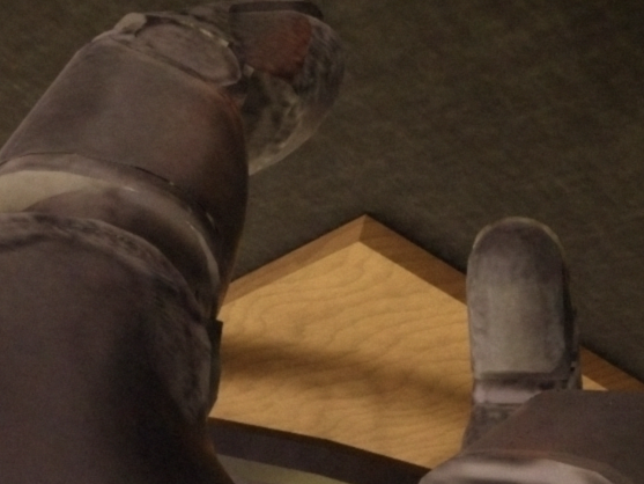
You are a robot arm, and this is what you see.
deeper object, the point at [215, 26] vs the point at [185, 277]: point at [215, 26]
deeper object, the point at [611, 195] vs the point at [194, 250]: point at [611, 195]
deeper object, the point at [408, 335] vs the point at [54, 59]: point at [408, 335]
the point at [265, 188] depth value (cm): 25.3
